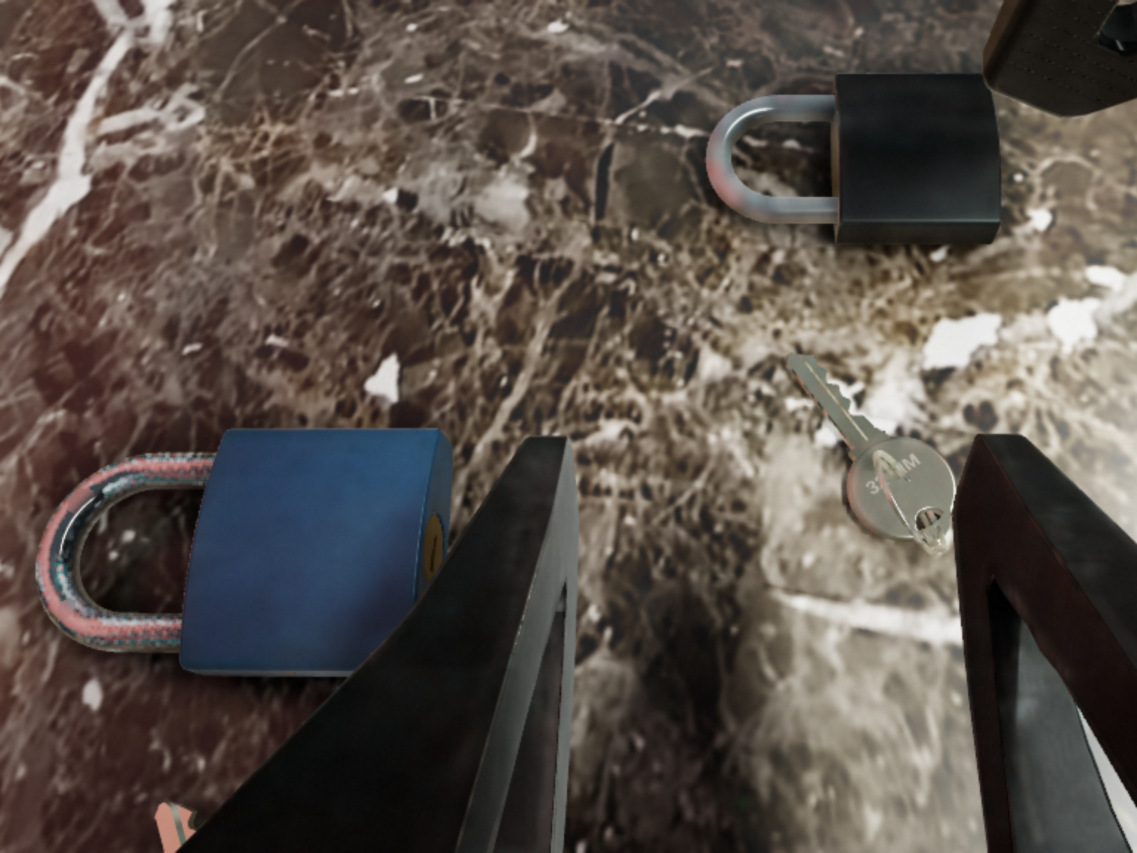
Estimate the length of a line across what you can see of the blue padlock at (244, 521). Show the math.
Actual span ~ 3.8 cm
Edge pixels: (244, 429), (244, 676)
Apparent span = 676 - 429 = 247 px
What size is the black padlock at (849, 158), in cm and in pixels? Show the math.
Actual span ~ 5.1 cm
Edge pixels: (706, 158), (1000, 158)
Apparent span = 1000 - 706 = 294 px
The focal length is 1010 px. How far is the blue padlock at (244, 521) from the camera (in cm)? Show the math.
Depth = focal length * actual span / apparent span = 1010 * 3.8 / 247 = 15.5 cm
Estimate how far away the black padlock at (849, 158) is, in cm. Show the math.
Depth = focal length * actual span / apparent span = 1010 * 5.1 / 294 = 17.5 cm
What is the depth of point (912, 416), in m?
0.169
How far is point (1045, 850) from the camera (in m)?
0.089
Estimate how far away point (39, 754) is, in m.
0.152
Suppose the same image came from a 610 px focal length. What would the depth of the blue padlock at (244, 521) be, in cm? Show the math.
Depth = focal length * actual span / apparent span = 610 * 3.8 / 247 = 9.4 cm
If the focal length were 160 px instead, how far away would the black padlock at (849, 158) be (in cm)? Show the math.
Depth = focal length * actual span / apparent span = 160 * 5.1 / 294 = 2.8 cm
